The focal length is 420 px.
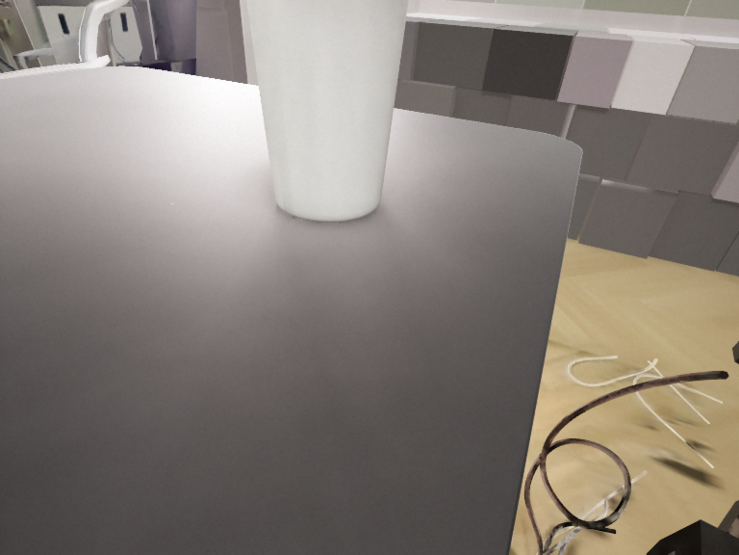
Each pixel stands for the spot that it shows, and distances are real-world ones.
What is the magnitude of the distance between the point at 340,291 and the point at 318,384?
0.06 m

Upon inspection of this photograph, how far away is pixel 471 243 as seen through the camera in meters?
0.24

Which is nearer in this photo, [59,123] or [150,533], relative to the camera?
[150,533]

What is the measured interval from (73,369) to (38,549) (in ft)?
0.21

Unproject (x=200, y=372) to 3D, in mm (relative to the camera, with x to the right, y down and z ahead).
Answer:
(-61, 34, 152)

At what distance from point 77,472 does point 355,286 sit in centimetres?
12.2

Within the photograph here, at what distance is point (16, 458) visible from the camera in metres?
0.12

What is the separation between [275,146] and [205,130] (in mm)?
202

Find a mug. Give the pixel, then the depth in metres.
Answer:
[328,171], 0.231 metres

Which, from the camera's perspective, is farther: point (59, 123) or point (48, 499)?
point (59, 123)

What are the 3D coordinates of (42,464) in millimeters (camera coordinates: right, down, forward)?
(-93, 53, 120)

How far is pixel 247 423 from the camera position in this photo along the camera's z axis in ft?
0.44

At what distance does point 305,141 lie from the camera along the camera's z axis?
0.729 ft

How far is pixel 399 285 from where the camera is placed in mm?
203

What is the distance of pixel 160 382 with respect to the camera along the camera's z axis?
147 mm

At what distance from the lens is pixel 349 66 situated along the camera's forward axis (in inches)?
7.92

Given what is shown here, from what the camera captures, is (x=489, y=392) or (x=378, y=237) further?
(x=378, y=237)

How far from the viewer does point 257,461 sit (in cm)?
12.5
